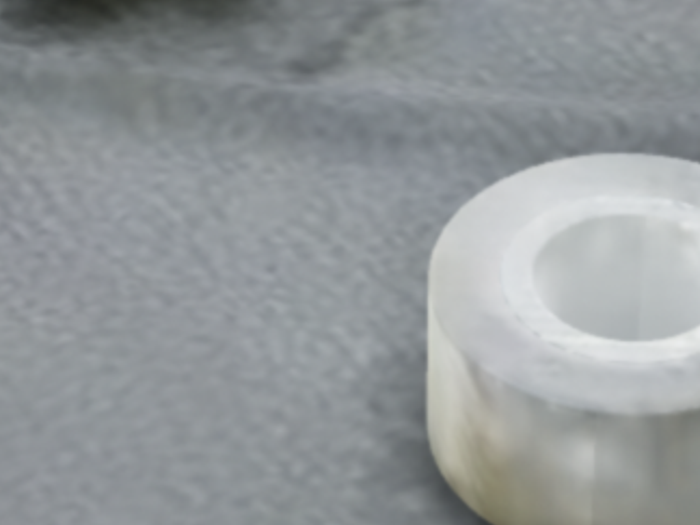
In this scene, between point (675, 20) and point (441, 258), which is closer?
point (441, 258)

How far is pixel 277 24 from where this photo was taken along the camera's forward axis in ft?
1.806

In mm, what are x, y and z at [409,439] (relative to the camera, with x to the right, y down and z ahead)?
(8, 24, 477)

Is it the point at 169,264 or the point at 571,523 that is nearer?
the point at 571,523

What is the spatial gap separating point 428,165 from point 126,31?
59mm

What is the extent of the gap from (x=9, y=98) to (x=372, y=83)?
0.183 ft

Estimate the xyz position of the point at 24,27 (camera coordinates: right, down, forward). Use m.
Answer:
(-0.051, -0.037, 0.550)

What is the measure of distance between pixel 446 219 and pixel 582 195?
43mm

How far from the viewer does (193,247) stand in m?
0.509

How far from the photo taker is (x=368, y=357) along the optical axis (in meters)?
0.490

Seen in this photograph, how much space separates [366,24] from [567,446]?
0.405 feet

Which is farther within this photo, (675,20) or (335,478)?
(675,20)

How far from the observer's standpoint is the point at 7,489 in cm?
47.0

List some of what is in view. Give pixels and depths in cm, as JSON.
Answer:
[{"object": "clear tape roll", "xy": [558, 389], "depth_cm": 44.3}]

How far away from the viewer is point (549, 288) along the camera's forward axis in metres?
0.472

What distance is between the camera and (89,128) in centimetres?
53.0

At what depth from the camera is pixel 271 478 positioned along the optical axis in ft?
1.547

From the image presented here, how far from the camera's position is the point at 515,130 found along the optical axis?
524 mm
